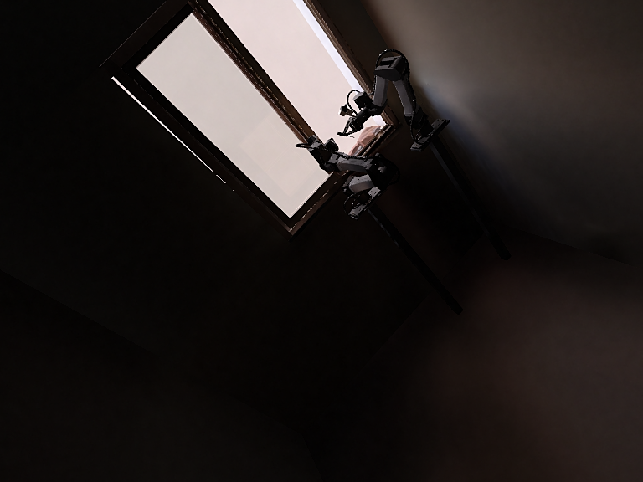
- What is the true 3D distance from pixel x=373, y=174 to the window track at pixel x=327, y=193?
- 0.58 metres
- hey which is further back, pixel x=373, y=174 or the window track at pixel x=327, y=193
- the window track at pixel x=327, y=193
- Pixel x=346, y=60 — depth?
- 1.92 metres
